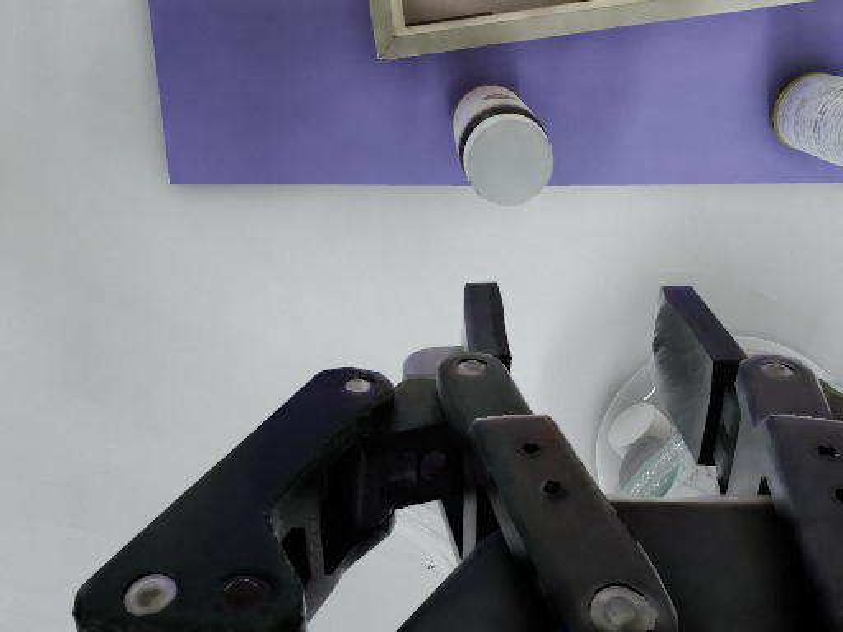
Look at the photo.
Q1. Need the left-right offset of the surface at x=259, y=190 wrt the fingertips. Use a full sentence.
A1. The arm's lateral step to align the jaws with the surface at x=259, y=190 is 3.6 inches to the left.

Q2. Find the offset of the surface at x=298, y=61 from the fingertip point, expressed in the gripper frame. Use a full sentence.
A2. Expressed in the hand's own frame, the displacement to the surface at x=298, y=61 is 2.9 inches to the left, 1.7 inches up and 4.3 inches forward.

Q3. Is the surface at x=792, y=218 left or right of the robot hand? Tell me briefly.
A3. Measured against the claw, the surface at x=792, y=218 lies right.

